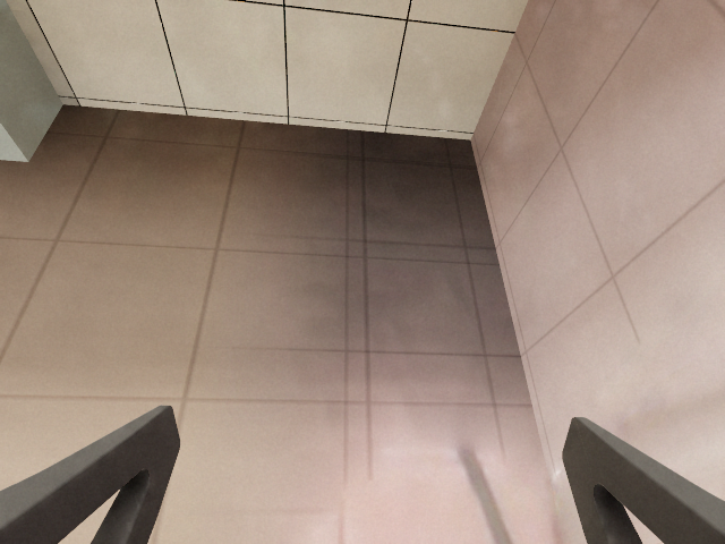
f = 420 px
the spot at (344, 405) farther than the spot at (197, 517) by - 11 cm
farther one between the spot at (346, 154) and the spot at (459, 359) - the spot at (346, 154)
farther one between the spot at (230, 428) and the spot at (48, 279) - the spot at (48, 279)
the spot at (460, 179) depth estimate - 103 cm
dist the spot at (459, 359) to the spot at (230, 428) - 41 cm
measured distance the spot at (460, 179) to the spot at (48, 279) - 89 cm
